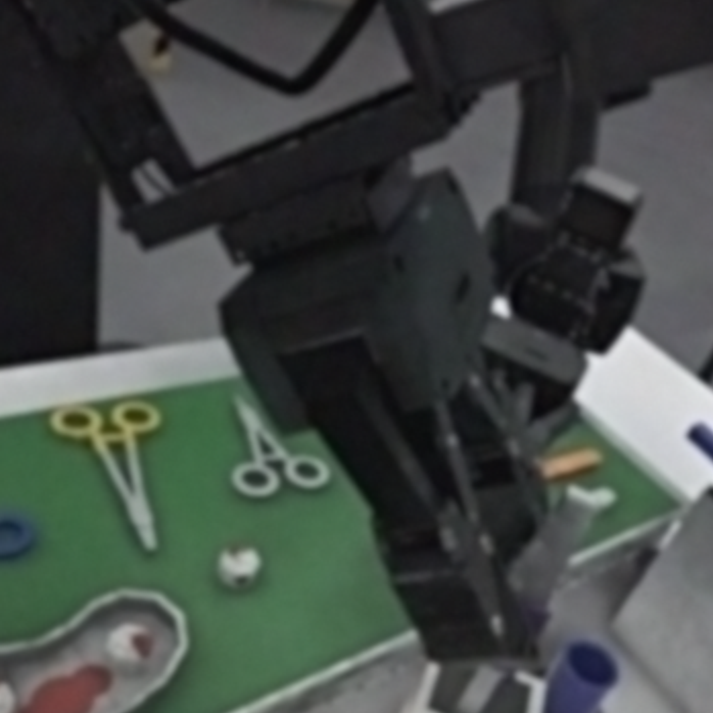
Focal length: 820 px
* **distance from the needle holder @ 135,511 to the dish @ 82,683:** 4.2 inches.
* **depth at the needle holder @ 135,511:** 17.7 inches.
* **the dish @ 82,683 distance to camera:** 14.3 inches.
* **the point at 560,697 depth:** 18.1 inches.
* **camera range to the blue cylindrical container @ 597,673:** 18.8 inches.
